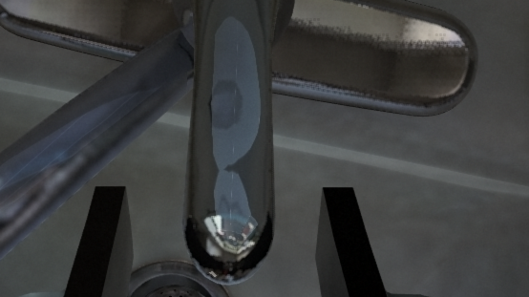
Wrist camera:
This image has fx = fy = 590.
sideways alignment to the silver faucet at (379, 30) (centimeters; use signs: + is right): 7.7
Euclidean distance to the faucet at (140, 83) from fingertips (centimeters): 10.6
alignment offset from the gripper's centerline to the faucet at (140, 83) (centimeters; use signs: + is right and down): -3.3, 1.7
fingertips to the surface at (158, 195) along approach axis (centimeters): 29.2
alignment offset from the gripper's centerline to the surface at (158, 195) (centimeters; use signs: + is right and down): -5.5, 22.7
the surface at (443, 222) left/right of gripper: right
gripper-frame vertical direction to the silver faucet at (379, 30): down
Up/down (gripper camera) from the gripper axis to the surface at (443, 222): down
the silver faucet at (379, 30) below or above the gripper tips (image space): above
